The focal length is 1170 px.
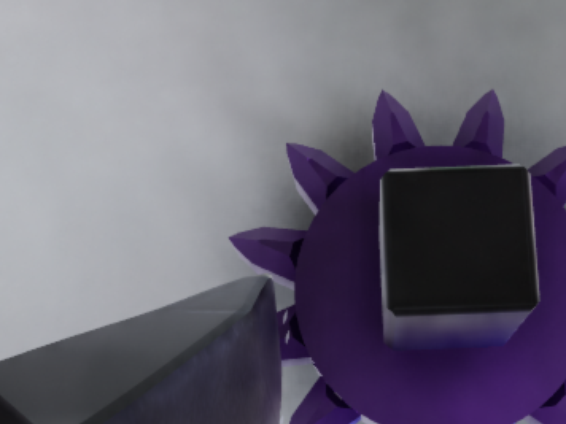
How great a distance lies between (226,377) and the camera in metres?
0.081

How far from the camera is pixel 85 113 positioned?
0.561 feet

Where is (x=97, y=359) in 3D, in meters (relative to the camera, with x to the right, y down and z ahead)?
(-0.011, 0.009, 0.072)

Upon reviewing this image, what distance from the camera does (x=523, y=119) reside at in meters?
0.166

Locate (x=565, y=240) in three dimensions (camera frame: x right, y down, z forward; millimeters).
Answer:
(32, 3, 131)

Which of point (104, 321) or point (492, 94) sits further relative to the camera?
point (104, 321)

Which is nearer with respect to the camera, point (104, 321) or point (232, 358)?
point (232, 358)

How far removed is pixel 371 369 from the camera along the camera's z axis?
130 mm

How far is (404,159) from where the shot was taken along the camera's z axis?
0.135 meters

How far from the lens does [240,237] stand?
5.36 inches

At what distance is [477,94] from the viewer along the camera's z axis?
0.549 feet

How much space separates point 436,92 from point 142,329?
96mm

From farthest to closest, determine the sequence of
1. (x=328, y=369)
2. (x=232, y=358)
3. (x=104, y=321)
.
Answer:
(x=104, y=321) → (x=328, y=369) → (x=232, y=358)

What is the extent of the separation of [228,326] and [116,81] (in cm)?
9.5

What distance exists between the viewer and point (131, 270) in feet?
0.541

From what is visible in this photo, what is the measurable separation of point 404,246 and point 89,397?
0.049 metres
